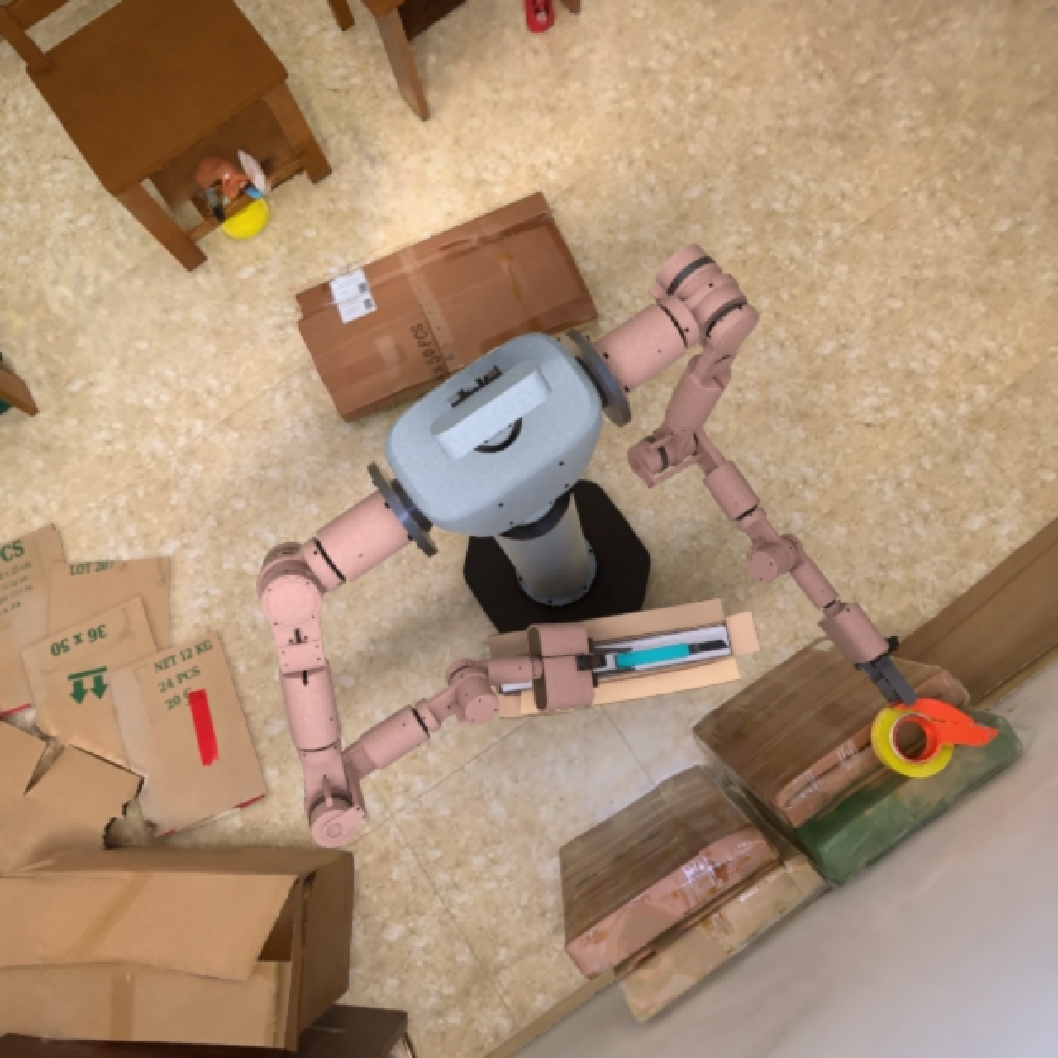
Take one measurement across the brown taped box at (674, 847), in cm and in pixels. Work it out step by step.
Actual size: about 40.3 cm
Edges: (563, 923), (736, 806)
Size in pixels = sqrt((736 - 563)^2 + (923 - 806)^2) = 209 px
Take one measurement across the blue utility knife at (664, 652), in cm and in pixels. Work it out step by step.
Actual size: about 20.6 cm
Edges: (615, 661), (725, 643)
Size in pixels = sqrt((725 - 615)^2 + (661 - 643)^2) = 111 px
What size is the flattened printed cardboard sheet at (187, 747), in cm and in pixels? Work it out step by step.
Actual size: about 47.3 cm
Edges: (157, 653), (211, 821)
Size in pixels = sqrt((211 - 157)^2 + (821 - 653)^2) = 176 px
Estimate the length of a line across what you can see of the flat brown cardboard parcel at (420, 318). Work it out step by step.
Actual size: about 78.8 cm
Edges: (314, 363), (573, 254)
Size in pixels = sqrt((573 - 314)^2 + (363 - 254)^2) = 281 px
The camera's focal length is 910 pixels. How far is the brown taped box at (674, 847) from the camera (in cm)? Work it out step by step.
Distance from the camera = focal length * actual size / size in pixels = 910 * 40.3 / 209 = 175.5 cm
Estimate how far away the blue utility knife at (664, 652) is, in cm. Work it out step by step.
Distance from the camera = focal length * actual size / size in pixels = 910 * 20.6 / 111 = 168.9 cm
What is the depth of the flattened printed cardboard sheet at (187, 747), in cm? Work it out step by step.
Distance from the camera = focal length * actual size / size in pixels = 910 * 47.3 / 176 = 244.6 cm
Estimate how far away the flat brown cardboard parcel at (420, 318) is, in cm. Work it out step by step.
Distance from the camera = focal length * actual size / size in pixels = 910 * 78.8 / 281 = 255.2 cm
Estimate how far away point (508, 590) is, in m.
2.40
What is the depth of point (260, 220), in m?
2.72
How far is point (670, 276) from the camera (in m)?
1.37
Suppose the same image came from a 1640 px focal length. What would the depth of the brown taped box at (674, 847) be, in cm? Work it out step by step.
Distance from the camera = focal length * actual size / size in pixels = 1640 * 40.3 / 209 = 316.2 cm
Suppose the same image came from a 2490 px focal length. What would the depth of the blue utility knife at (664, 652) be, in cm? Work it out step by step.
Distance from the camera = focal length * actual size / size in pixels = 2490 * 20.6 / 111 = 462.1 cm
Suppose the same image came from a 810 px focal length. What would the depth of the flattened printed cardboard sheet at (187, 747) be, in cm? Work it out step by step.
Distance from the camera = focal length * actual size / size in pixels = 810 * 47.3 / 176 = 217.7 cm
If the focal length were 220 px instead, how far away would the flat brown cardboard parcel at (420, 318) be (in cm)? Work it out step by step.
Distance from the camera = focal length * actual size / size in pixels = 220 * 78.8 / 281 = 61.7 cm
